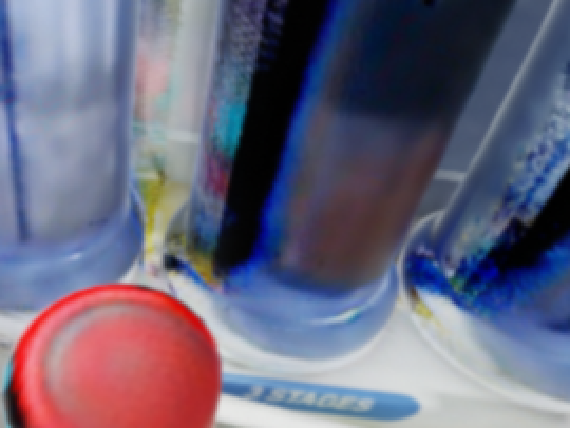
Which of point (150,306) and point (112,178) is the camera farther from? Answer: Point (112,178).
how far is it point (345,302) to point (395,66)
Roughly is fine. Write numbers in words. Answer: Four inches.
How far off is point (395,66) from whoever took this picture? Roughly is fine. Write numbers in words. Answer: Six inches.
